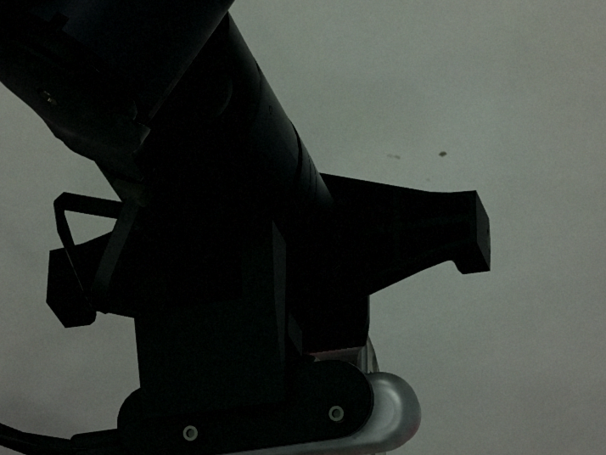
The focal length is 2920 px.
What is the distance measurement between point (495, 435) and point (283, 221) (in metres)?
0.391

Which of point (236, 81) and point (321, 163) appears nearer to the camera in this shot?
point (236, 81)

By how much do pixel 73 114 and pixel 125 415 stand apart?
0.363 feet

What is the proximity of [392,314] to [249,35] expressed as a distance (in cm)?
16.8

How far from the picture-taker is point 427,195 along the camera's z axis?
3.062ft

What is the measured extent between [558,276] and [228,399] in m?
0.452

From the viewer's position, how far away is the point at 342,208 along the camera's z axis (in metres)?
0.943

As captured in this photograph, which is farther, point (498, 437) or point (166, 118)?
point (498, 437)

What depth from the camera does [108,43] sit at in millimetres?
797

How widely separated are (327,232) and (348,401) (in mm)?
71

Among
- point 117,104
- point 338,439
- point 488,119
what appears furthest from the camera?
point 488,119

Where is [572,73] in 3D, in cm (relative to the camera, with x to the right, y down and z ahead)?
(12.6, -7.2, 136.5)

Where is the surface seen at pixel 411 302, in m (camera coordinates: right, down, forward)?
(0.048, 0.033, 1.299)

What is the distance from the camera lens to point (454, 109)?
1355mm

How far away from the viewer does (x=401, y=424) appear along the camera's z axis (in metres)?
0.872

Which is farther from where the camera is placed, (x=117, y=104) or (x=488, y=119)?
(x=488, y=119)

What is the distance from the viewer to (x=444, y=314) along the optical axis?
1.295 m

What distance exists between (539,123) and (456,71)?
1.90 inches

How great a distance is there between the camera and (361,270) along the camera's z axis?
93.2 cm

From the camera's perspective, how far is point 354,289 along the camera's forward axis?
0.924 meters

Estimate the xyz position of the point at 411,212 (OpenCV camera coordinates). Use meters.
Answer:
(0.035, -0.005, 0.937)

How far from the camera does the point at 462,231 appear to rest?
92.7cm

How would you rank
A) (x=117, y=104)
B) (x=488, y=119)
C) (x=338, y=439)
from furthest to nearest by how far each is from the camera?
1. (x=488, y=119)
2. (x=338, y=439)
3. (x=117, y=104)
